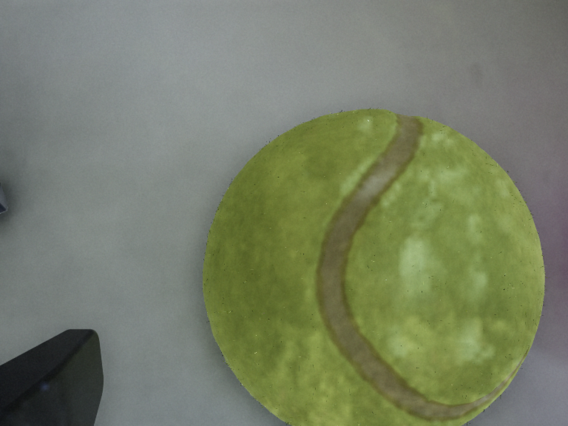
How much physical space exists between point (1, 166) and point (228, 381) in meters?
0.075

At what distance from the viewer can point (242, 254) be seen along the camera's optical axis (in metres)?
0.097

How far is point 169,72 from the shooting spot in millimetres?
161

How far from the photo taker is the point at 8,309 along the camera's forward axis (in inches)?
5.41

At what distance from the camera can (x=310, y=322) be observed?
0.090 meters

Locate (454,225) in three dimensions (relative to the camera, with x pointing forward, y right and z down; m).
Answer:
(0.090, 0.025, 0.002)

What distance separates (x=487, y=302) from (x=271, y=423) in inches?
2.63

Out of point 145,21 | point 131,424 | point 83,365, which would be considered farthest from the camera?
point 145,21

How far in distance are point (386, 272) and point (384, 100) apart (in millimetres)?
89

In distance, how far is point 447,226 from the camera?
89mm

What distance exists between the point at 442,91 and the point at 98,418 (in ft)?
0.396

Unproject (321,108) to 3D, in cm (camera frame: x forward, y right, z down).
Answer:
(16.3, 1.0, -2.8)

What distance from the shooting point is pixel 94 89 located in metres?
0.156

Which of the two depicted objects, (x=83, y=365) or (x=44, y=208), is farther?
(x=44, y=208)

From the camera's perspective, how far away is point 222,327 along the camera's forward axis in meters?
0.103

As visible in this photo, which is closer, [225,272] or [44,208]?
[225,272]

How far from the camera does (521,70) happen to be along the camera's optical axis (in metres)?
0.175
